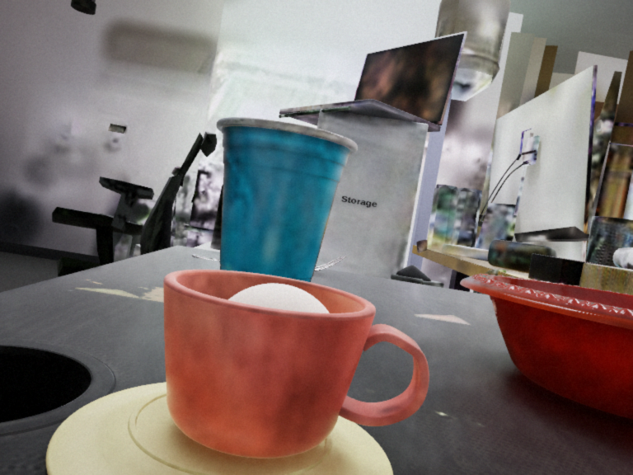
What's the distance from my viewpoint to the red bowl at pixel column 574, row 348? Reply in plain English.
It's roughly 23.0 cm from the lens.

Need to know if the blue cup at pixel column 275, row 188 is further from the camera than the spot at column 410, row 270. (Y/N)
N

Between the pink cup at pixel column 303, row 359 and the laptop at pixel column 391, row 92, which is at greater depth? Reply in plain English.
That would be the laptop.

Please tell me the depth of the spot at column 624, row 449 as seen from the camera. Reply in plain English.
Estimated at 19.4 cm.

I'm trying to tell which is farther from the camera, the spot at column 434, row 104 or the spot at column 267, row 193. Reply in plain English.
Probably the spot at column 434, row 104.

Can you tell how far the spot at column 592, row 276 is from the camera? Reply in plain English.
Estimated at 69.2 cm.

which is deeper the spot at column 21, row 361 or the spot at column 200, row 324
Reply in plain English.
I'd go with the spot at column 21, row 361.

